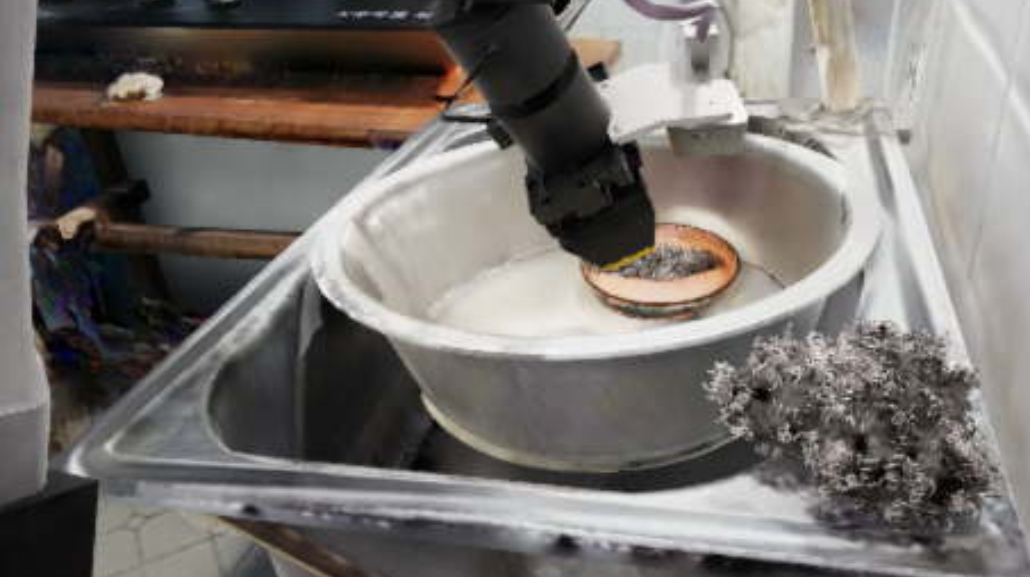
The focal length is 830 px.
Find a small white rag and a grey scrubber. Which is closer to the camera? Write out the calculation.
Small white rag: at (142, 87), depth ≈ 93.0 cm
Grey scrubber: at (910, 414), depth ≈ 28.4 cm
Depths: 28.4 < 93.0
Answer: grey scrubber
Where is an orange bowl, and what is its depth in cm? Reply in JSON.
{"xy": [662, 303], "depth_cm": 59.6}
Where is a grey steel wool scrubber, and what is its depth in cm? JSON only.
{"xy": [671, 266], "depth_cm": 64.6}
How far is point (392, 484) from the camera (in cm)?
33.0
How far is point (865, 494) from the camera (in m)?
0.28
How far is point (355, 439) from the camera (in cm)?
58.2
